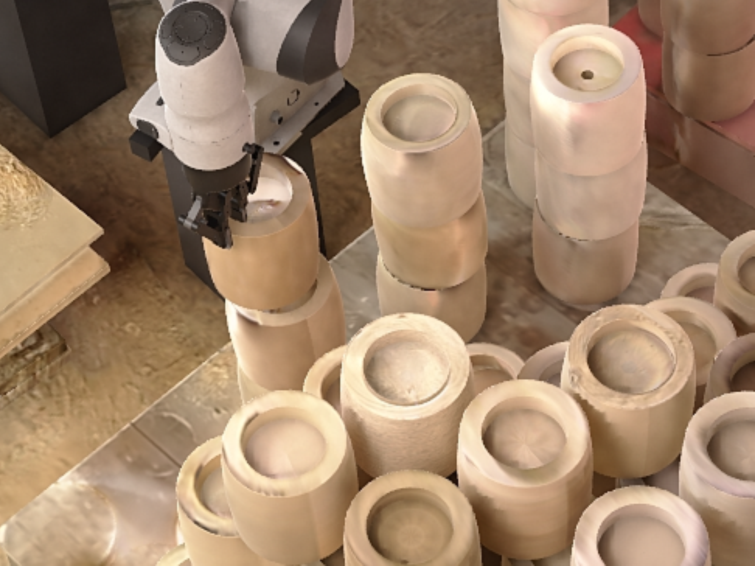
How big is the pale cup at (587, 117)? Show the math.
Actual span ≈ 18.0 cm
Edge pixels: (587, 23), (587, 175)
Apparent span = 175 - 23 = 152 px
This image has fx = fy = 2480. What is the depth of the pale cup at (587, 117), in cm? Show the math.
Depth = focal length * actual span / apparent span = 2480 * 18.0 / 152 = 293.7 cm
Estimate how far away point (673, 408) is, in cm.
244.3
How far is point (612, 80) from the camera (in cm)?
289.3
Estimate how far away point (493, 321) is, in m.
3.155
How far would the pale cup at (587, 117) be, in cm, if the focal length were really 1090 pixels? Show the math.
Depth = focal length * actual span / apparent span = 1090 * 18.0 / 152 = 129.1 cm
